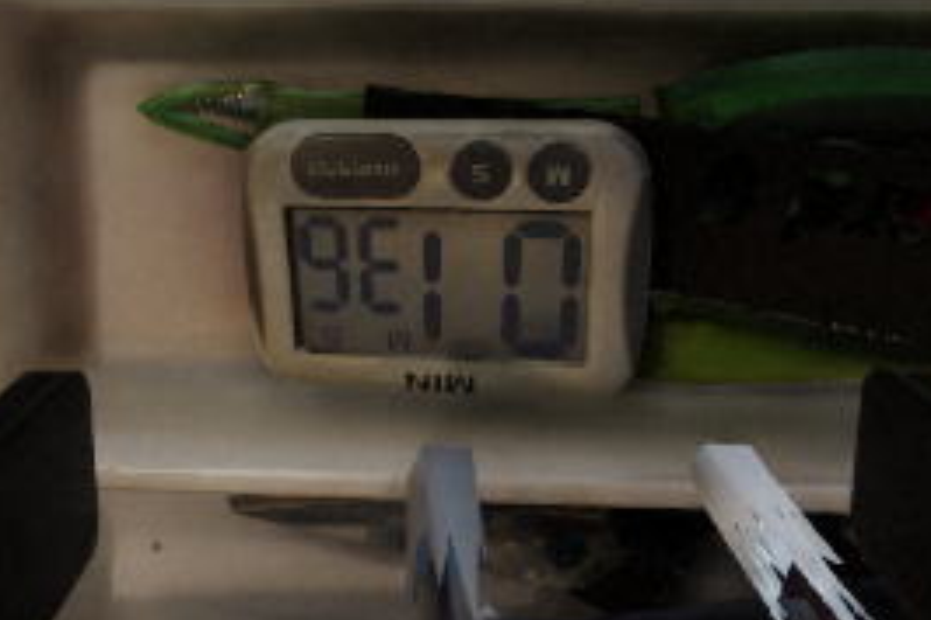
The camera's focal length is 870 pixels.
estimated width of the digital timer ... 8.4cm.
the black blade guard camera range ... 18.2cm.
